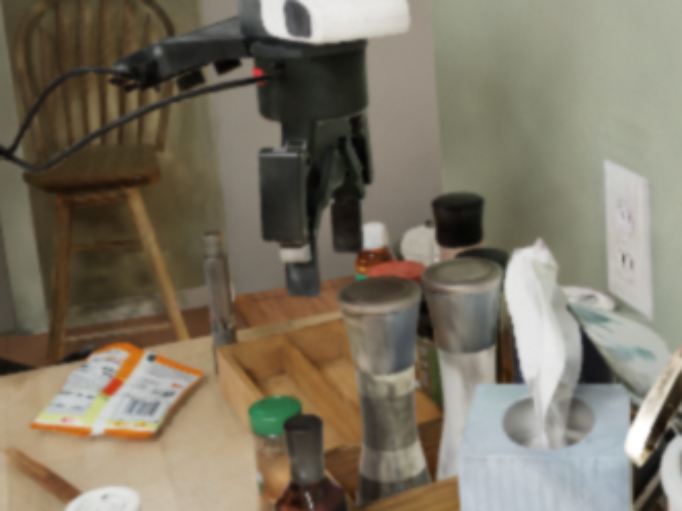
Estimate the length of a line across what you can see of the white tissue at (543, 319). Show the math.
Actual span ≈ 13.5 cm
Opposite edges: (528, 248), (566, 428)
Span in pixels = √((566 - 528)² + (428 - 248)²) = 184 px
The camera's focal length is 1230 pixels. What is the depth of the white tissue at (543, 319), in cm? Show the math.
Distance = focal length × actual span / span in pixels = 1230 × 13.5 / 184 = 90.2 cm
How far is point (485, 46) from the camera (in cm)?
124.3
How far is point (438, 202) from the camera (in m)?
1.185
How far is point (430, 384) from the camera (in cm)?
109.2
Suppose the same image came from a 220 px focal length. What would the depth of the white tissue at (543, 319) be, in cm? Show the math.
Distance = focal length × actual span / span in pixels = 220 × 13.5 / 184 = 16.1 cm
